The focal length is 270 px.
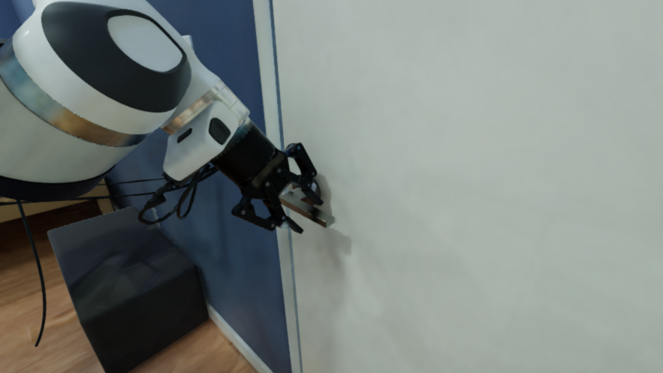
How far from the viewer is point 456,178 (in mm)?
317

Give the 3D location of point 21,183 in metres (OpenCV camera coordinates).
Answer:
(-0.239, -0.002, 0.224)

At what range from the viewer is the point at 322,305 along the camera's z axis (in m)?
0.606

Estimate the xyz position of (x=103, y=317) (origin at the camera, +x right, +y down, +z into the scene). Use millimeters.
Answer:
(-813, 474, 1015)

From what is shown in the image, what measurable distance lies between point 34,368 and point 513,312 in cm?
177.9

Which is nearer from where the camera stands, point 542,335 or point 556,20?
point 556,20

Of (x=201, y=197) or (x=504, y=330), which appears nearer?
(x=504, y=330)

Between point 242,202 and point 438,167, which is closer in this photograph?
point 438,167

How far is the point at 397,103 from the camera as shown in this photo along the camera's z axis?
1.113ft

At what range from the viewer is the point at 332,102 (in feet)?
1.343

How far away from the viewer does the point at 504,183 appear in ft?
0.928

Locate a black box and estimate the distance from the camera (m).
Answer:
(134, 284), 1.128 m

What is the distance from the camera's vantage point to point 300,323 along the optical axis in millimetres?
704

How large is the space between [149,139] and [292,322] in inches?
38.10

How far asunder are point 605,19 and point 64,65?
389mm

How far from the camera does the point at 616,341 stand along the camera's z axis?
256 mm

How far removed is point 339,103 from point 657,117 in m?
0.329

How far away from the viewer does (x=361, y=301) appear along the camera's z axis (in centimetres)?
51.0
